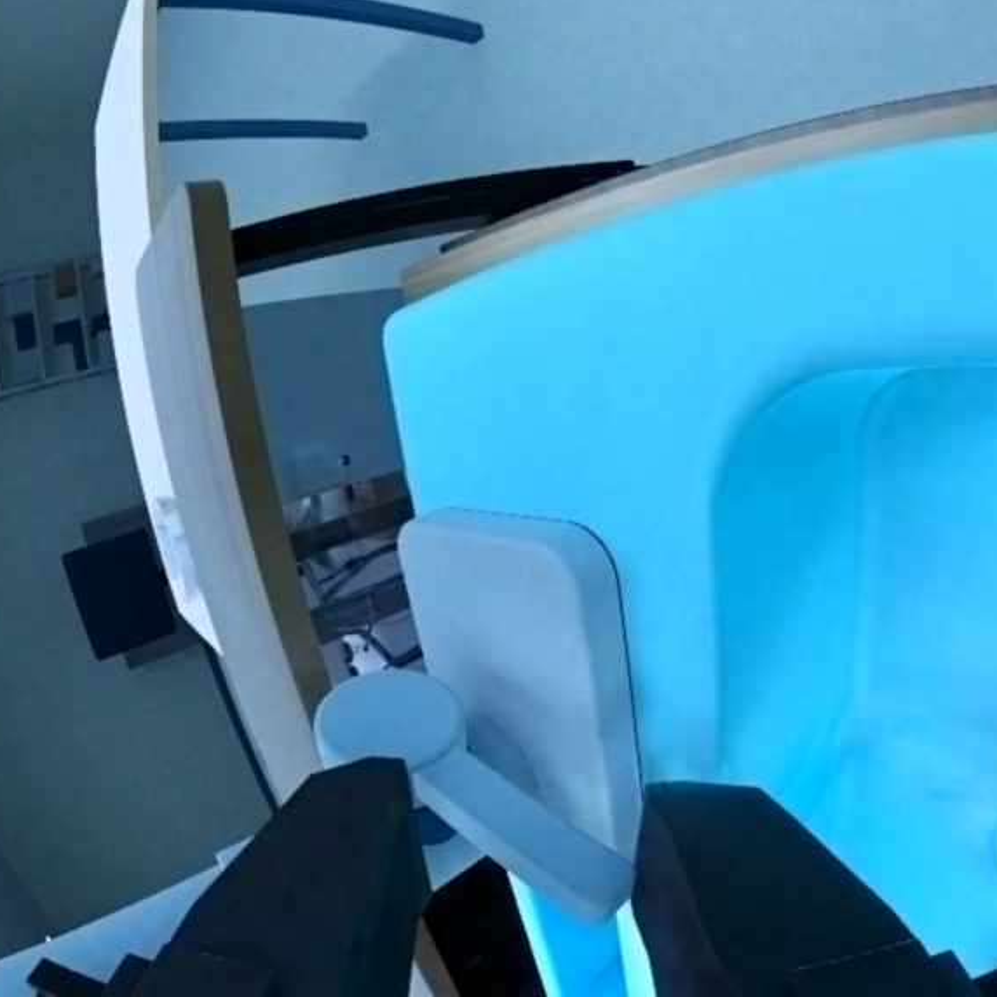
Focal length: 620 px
the gray faucet spout @ (490, 802) distance from lens (centimetres):
8.2
gripper-frame offset to the spot at (413, 476) (centimetres; use signs: + is right and down and forward):
(-2.4, -3.9, 6.2)
in-plane offset from the gripper axis to the spot at (928, 417) (centimetres; count right and down as positive):
(7.7, -5.5)
lateral correction for the gray faucet spout @ (490, 802) (centimetres; use signs: + is right):
-0.5
gripper approach offset of the spot at (928, 417) (centimetres):
3.8
